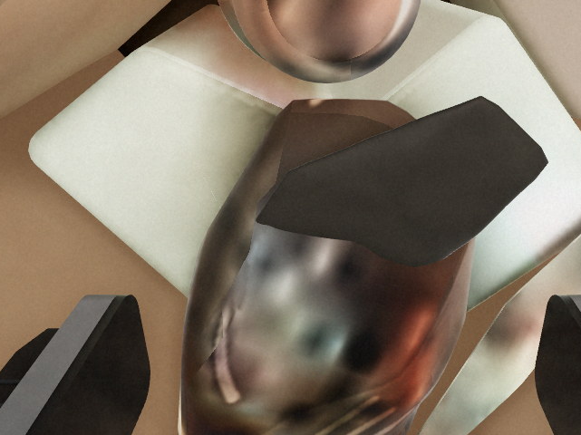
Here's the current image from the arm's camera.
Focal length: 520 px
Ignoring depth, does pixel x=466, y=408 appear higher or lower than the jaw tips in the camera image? lower
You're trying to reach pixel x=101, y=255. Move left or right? left
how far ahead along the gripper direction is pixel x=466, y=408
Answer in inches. about 0.8in
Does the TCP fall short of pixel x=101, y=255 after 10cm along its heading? no
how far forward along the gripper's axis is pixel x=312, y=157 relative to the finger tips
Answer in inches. about 0.7in
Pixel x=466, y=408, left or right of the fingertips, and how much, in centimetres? 2.9cm to the right
